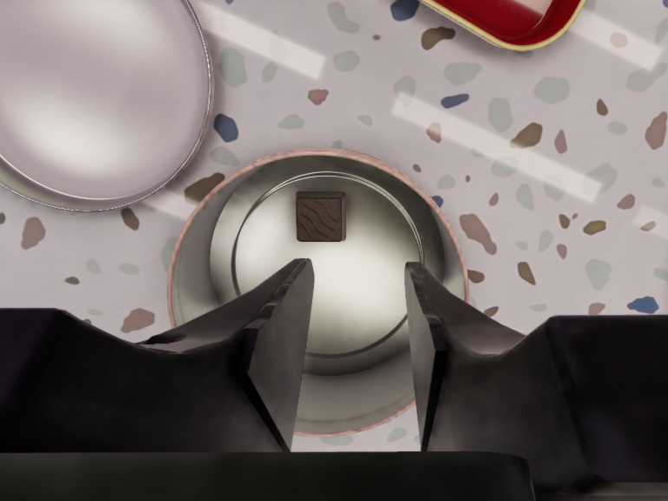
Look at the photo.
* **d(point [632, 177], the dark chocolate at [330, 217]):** 7in
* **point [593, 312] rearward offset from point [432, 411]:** 6in
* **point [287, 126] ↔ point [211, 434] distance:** 8in
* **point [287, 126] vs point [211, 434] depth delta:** 7in
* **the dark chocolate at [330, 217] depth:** 9in
